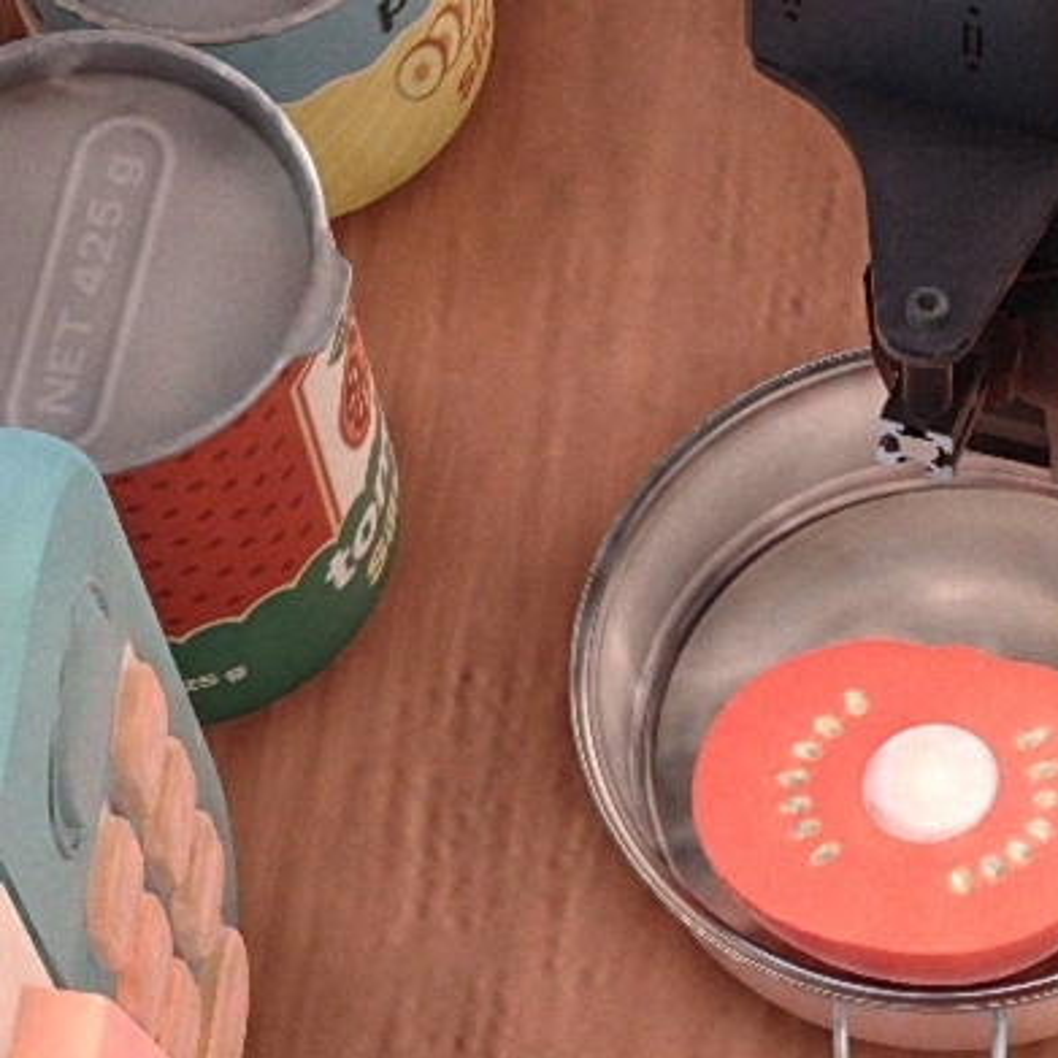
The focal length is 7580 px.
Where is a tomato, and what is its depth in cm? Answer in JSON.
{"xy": [837, 772], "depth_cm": 100.3}
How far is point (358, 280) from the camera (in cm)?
107.3
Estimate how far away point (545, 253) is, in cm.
107.3
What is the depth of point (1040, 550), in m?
1.047
